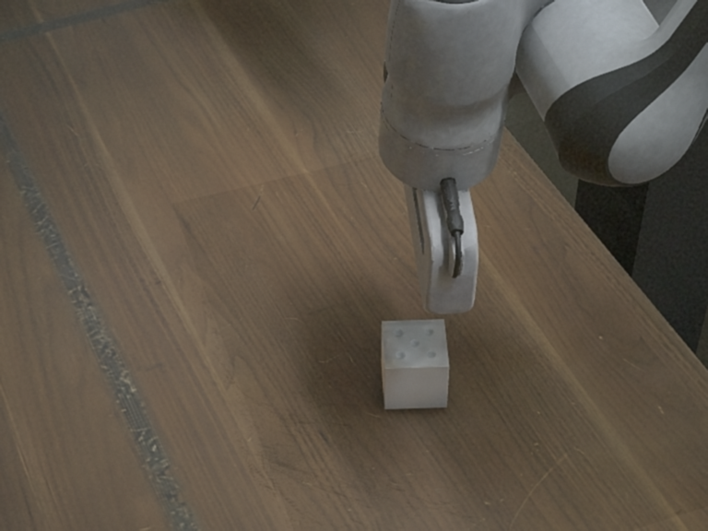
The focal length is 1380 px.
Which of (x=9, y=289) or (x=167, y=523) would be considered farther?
(x=9, y=289)

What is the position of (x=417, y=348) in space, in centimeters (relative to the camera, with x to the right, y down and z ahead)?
(5.2, 6.8, 114.4)

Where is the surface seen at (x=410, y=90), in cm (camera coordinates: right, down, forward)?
(3.7, -11.5, 91.1)

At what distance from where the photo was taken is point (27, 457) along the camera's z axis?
113.7cm

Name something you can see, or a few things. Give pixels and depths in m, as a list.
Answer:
- small white block [422, 361]: 1.133 m

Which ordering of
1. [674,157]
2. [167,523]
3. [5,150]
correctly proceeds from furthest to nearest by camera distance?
[5,150]
[167,523]
[674,157]

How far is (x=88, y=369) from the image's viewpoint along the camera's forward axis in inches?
47.43

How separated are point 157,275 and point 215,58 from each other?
34.0cm

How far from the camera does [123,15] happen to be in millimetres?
1589

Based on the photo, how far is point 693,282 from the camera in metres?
1.832

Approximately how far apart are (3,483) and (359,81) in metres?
0.606

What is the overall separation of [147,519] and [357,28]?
2.257 ft

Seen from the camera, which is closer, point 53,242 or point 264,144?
point 53,242

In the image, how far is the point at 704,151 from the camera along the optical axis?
5.437 feet

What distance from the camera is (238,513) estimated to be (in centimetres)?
109.5

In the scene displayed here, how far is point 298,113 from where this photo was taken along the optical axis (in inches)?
57.33

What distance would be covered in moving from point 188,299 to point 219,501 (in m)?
0.229

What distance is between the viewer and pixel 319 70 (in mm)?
1510
